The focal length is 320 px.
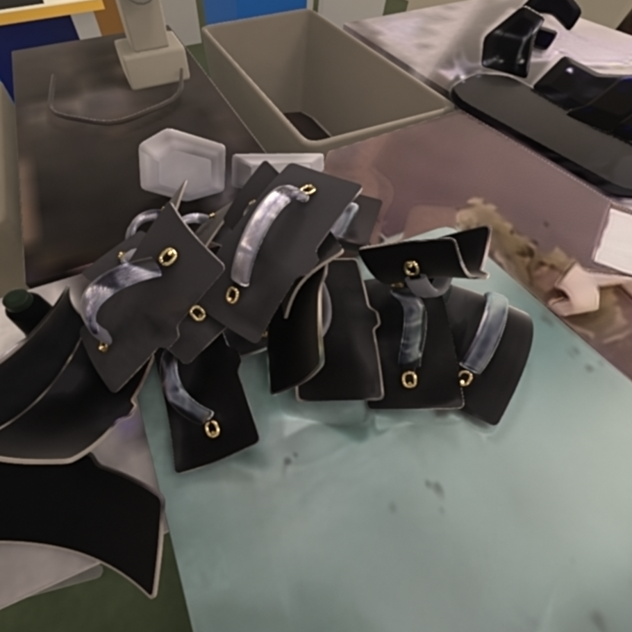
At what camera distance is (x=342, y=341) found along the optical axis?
0.476 m

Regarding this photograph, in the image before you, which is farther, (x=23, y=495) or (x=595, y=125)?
(x=595, y=125)

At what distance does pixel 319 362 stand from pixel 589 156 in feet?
3.137

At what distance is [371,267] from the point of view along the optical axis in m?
0.486

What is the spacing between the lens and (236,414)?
16.08 inches

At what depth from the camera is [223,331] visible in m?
0.508

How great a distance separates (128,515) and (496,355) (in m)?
0.530

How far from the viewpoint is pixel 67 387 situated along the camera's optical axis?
40.0cm

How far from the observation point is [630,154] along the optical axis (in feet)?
3.116

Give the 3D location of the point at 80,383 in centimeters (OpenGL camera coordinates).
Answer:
(-34.7, -9.9, -41.2)

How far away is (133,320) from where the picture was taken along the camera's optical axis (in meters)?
0.402

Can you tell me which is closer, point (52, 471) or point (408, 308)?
point (52, 471)

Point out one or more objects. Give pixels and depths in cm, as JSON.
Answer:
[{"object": "dark grey panel", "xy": [142, 306], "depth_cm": 39.7}]

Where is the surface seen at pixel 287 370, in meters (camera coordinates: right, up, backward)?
(-0.040, -0.073, -0.415)

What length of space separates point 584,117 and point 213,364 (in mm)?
1176

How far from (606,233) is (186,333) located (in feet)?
2.855

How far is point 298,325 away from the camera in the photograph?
429 millimetres

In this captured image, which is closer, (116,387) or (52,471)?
(52,471)
